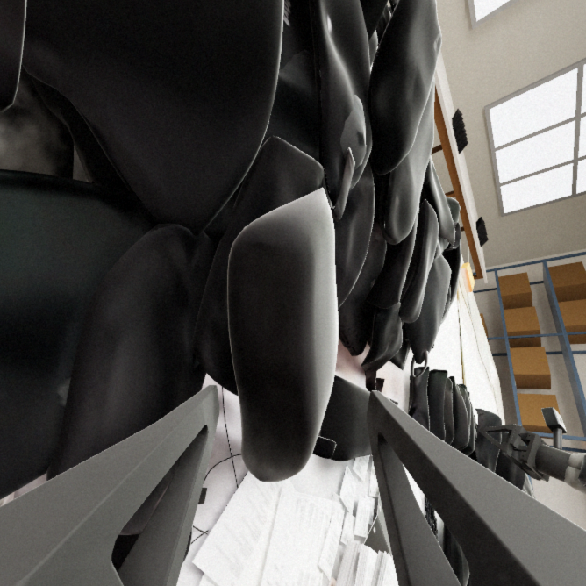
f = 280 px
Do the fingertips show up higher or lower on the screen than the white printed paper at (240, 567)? higher
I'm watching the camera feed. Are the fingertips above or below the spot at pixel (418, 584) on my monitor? above
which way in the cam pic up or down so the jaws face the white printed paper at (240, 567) down
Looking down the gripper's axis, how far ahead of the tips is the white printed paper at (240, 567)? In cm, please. 2 centimetres
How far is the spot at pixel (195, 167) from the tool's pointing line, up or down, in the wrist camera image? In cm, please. 8 centimetres up
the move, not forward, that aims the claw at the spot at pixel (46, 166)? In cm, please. 13 centimetres left; 9 centimetres up
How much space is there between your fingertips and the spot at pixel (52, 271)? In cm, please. 10 centimetres
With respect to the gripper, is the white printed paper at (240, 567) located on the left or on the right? left
